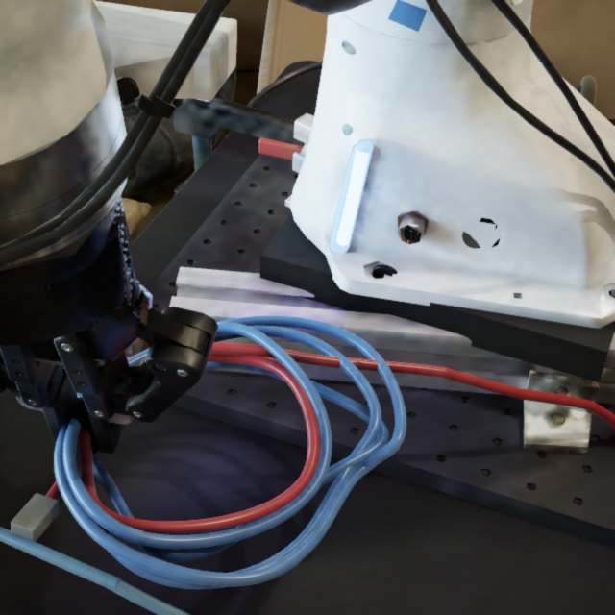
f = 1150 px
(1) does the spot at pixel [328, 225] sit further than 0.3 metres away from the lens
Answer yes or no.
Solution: Yes.
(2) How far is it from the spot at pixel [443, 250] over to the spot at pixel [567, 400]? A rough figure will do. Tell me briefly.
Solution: About 0.11 metres apart.
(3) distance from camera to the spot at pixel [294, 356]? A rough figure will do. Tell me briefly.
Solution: Looks like 0.57 metres.
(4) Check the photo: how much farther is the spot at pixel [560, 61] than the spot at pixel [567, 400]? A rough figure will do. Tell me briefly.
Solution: by 1.17 metres
